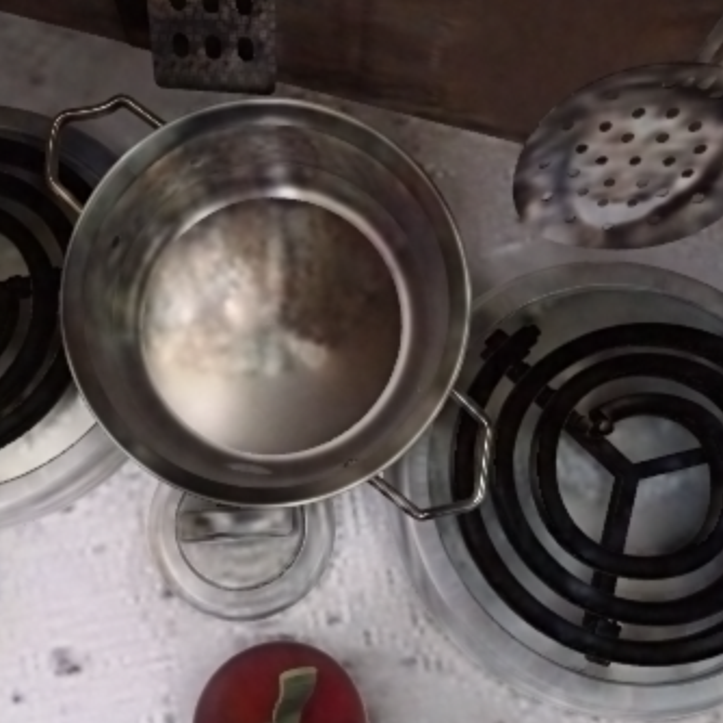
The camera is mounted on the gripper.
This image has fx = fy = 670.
Of the silver pot and the silver slotted spatula, the one in front from the camera's view is the silver slotted spatula.
In reality, the silver pot is 0.100 m wide.
